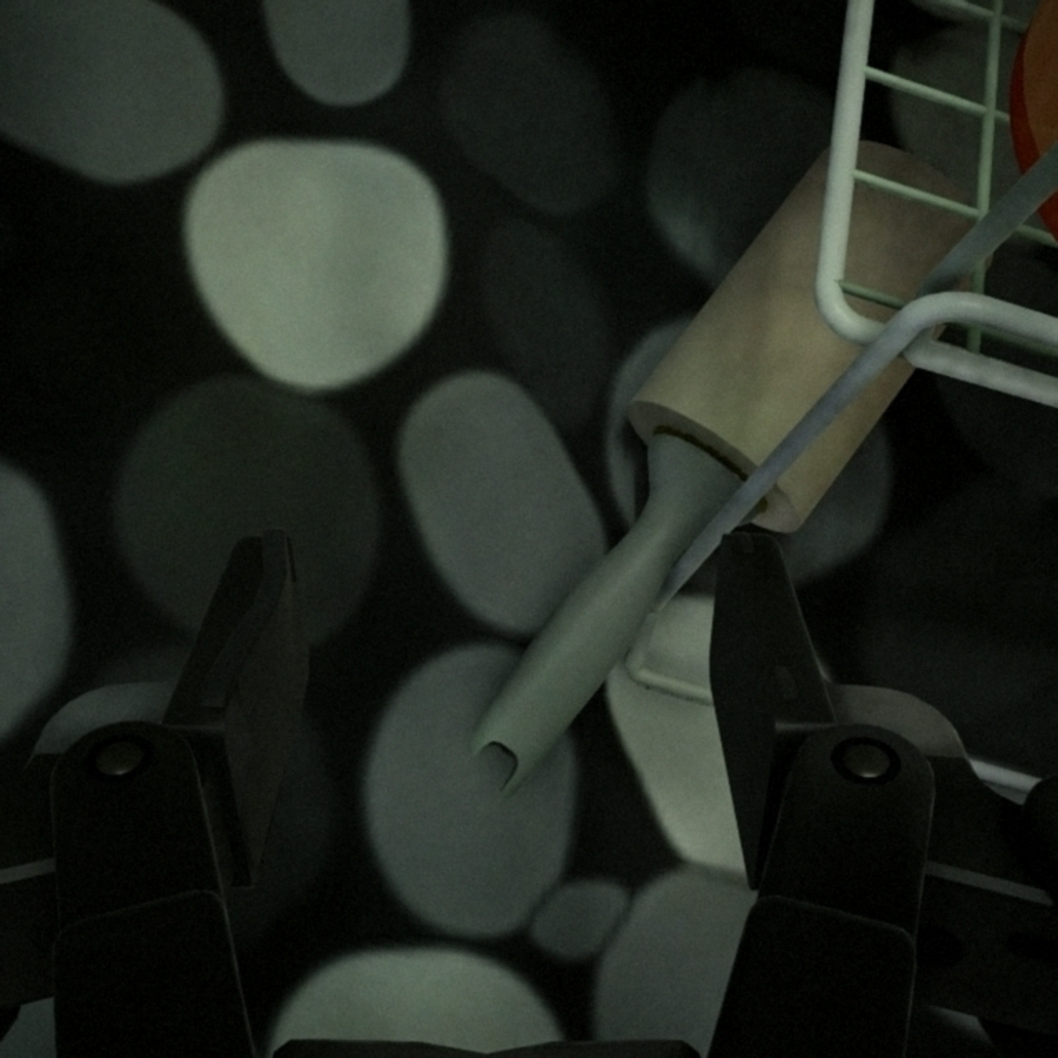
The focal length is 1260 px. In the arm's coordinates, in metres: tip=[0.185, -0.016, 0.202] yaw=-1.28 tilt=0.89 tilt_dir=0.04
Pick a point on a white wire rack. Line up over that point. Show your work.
White wire rack: pixel (838, 194)
Spot straight below the gripper: (296, 780)
Offset right in the image ≈ 0.083 m
Offset up in the image ≈ 0.102 m
Image right, in the arm's axes = (cos(yaw), sin(yaw)) = (cos(-1.28), sin(-1.28)) = (0.287, -0.958)
Image up, in the arm's axes = (-sin(yaw), cos(yaw)) = (0.958, 0.287)
Move = offset right * image right + offset up * image up = 0.083 * (0.287, -0.958) + 0.102 * (0.958, 0.287) = (0.122, -0.050) m
New position = tip + move = (0.185, -0.016) + (0.122, -0.050) = (0.307, -0.066) m
Length of the move = sqrt(0.122^2 + (-0.050)^2) = 0.132 m
Lined up already (within 0.02 m)? 0.132 >= 0.02, so no
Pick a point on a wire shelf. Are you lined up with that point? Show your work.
Wire shelf: pixel (1002, 221)
Spot straight below the gripper: (296, 780)
Offset right in the image ≈ 0.090 m
Offset up in the image ≈ 0.074 m
Image right, in the arm's axes = (cos(yaw), sin(yaw)) = (cos(-1.28), sin(-1.28)) = (0.287, -0.958)
Image up, in the arm's axes = (-sin(yaw), cos(yaw)) = (0.958, 0.287)
Move = offset right * image right + offset up * image up = 0.090 * (0.287, -0.958) + 0.074 * (0.958, 0.287) = (0.097, -0.065) m
New position = tip + move = (0.185, -0.016) + (0.097, -0.065) = (0.282, -0.081) m
Length of the move = sqrt(0.097^2 + (-0.065)^2) = 0.117 m
Lined up (within 0.02 m)? 0.117 >= 0.02, so no
